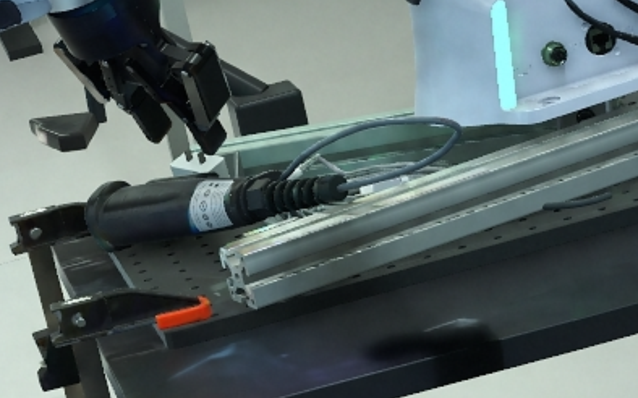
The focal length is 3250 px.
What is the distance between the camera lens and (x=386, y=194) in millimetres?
2219

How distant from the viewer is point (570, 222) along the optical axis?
2.207 m

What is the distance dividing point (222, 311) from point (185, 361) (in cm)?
6.1

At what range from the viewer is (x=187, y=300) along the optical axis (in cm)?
217.7

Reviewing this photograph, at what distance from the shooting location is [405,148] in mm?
2429

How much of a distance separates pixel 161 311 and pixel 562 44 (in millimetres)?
341

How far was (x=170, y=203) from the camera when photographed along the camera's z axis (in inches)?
91.12

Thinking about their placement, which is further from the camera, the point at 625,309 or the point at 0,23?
the point at 0,23

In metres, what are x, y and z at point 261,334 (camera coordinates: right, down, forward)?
(-0.038, 0.090, 2.160)

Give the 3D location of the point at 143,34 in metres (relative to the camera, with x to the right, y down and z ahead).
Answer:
(-0.122, -0.114, 2.265)

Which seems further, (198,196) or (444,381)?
(198,196)

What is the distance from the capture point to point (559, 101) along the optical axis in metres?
2.247

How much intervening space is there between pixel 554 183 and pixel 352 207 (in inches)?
5.69

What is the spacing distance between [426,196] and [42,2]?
0.965 ft

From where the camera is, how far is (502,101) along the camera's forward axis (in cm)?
225.7

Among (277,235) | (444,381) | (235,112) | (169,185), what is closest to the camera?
(444,381)

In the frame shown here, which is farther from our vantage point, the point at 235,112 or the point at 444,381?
the point at 235,112

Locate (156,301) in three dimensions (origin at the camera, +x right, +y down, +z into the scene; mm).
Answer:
(-109, 69, 2175)

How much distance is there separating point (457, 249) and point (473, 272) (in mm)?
21

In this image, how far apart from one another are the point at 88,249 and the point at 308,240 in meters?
0.328

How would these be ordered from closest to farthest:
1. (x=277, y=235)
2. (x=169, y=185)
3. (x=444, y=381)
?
(x=444, y=381), (x=277, y=235), (x=169, y=185)

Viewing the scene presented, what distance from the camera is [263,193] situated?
2.253m

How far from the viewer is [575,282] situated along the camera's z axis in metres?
2.125
